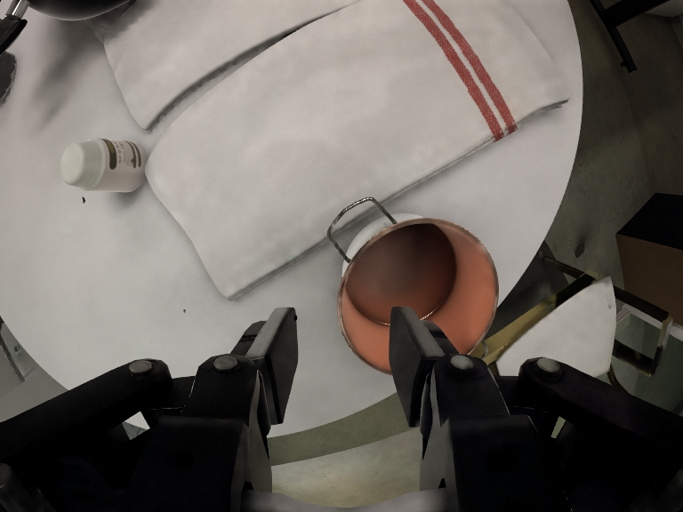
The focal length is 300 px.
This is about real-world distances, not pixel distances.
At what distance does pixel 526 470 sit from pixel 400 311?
0.069 metres

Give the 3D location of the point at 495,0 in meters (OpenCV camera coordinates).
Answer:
(0.129, -0.214, 0.164)

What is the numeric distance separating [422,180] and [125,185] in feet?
0.739

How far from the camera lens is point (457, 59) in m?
0.182

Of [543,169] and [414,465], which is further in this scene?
[414,465]

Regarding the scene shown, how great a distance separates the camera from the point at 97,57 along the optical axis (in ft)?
0.586

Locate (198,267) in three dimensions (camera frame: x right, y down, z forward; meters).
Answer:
(-0.113, 0.009, 0.221)

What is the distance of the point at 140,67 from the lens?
0.585 ft

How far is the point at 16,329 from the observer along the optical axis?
239mm

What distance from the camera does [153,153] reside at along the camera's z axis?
0.196 meters

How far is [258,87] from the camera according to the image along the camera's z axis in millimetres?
187

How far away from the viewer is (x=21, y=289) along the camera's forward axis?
226 millimetres

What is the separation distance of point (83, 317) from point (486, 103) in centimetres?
42.5

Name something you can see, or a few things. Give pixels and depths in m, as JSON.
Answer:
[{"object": "white towel", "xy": [397, 110], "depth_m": 0.192}, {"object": "small bottle", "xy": [131, 157], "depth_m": 0.181}, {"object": "white chair", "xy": [573, 333], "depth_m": 0.574}, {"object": "small metal pot", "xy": [418, 268], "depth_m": 0.221}]

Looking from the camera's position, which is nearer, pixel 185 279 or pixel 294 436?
pixel 185 279

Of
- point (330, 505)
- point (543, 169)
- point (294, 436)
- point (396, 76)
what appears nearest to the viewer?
point (396, 76)

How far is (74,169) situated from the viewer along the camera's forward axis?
0.135 m

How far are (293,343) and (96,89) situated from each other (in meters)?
0.299
